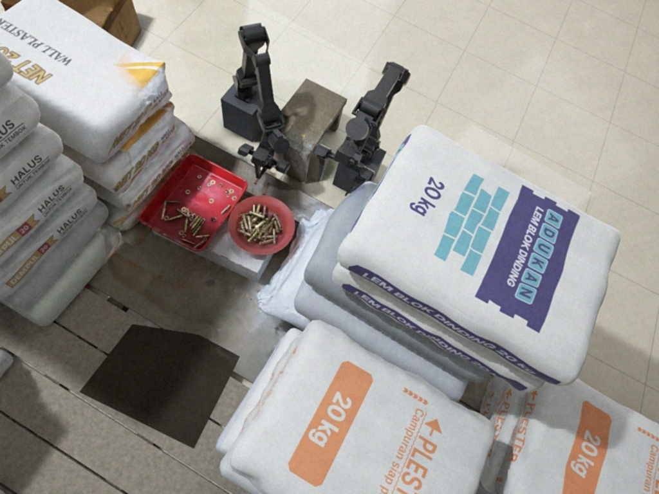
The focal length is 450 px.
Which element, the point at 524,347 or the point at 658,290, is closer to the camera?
the point at 524,347

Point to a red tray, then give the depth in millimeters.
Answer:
(178, 184), 1548 millimeters

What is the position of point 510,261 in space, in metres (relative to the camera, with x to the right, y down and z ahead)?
(0.345, 0.028, 0.856)

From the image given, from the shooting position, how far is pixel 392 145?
6.494 feet

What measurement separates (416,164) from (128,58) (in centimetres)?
87.9

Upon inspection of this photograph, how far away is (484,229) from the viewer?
0.877 m

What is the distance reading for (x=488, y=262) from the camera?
2.783ft

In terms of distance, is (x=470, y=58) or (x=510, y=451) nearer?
(x=510, y=451)

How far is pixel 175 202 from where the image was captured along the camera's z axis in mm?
1513

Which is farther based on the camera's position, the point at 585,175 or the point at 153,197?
the point at 585,175

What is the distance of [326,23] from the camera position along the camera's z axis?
2220 millimetres

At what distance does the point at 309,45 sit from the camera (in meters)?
2.145

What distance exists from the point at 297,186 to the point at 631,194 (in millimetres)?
1544

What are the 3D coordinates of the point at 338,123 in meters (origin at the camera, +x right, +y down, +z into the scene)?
(0.037, -0.530, 1.914)

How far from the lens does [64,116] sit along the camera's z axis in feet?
3.704

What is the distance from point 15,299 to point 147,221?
1.407ft

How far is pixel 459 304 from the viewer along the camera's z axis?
2.681ft

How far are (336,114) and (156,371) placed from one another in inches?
44.70
